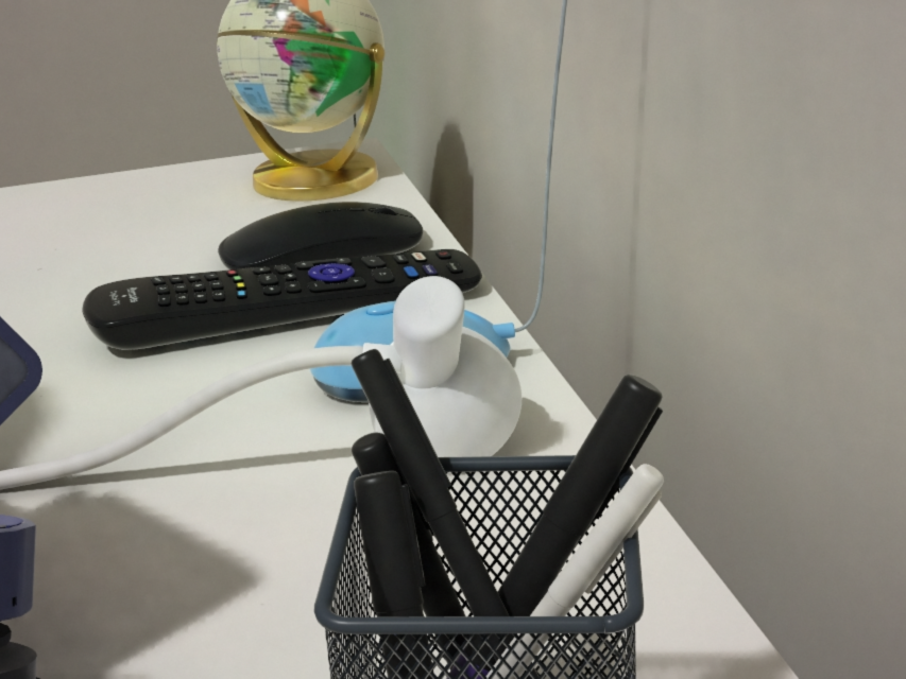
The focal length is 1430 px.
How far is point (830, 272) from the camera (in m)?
0.490
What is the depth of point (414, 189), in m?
0.883
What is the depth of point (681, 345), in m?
0.636
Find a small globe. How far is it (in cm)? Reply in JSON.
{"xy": [283, 40], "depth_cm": 82.4}
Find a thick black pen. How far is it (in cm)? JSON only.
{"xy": [574, 495], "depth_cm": 36.8}
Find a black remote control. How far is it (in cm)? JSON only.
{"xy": [189, 318], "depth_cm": 67.7}
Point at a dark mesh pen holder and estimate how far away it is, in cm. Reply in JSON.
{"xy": [334, 566], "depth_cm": 34.0}
